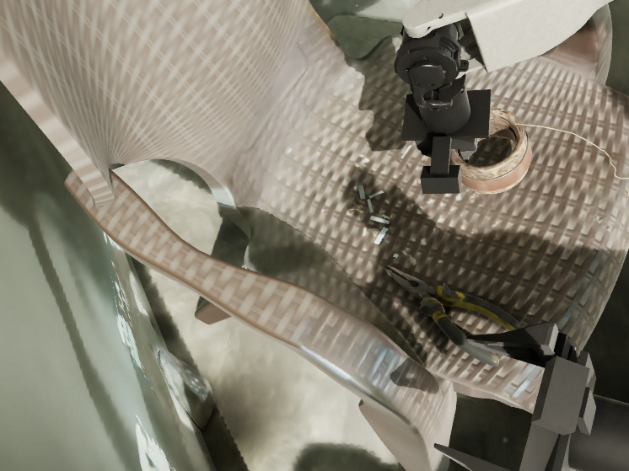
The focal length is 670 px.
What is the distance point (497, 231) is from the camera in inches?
33.53

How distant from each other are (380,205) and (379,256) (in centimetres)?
8.6

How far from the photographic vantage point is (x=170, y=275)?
68.4cm

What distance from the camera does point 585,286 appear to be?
2.562 ft

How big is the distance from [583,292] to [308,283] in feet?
1.101

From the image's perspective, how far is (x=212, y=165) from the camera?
34.01 inches

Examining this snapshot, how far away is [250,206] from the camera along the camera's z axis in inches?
36.56

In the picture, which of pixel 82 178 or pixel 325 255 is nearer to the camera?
pixel 82 178

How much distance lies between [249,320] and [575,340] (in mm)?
390

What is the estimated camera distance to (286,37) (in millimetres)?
917

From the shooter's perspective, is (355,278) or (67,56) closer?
(67,56)

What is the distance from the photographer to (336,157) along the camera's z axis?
971mm

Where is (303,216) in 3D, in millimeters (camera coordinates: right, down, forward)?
(-14, -26, 929)

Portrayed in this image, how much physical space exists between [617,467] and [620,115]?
0.544 m

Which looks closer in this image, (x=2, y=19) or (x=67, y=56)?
(x=2, y=19)

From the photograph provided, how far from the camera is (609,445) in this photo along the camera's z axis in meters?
0.465

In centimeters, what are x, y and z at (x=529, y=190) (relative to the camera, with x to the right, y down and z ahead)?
(28.4, -5.9, 86.2)

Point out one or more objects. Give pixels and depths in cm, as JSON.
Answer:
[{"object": "clear plastic wrap", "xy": [193, 393], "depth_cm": 109.1}]
